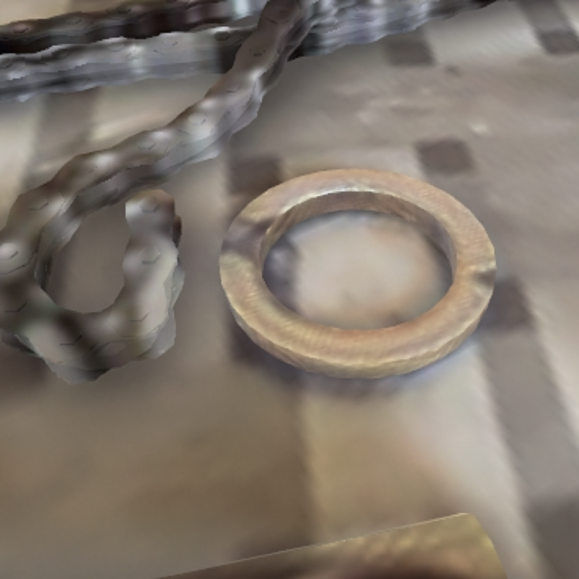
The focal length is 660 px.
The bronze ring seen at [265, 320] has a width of 5.0 cm.
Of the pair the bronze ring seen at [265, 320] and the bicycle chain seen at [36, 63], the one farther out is the bicycle chain.
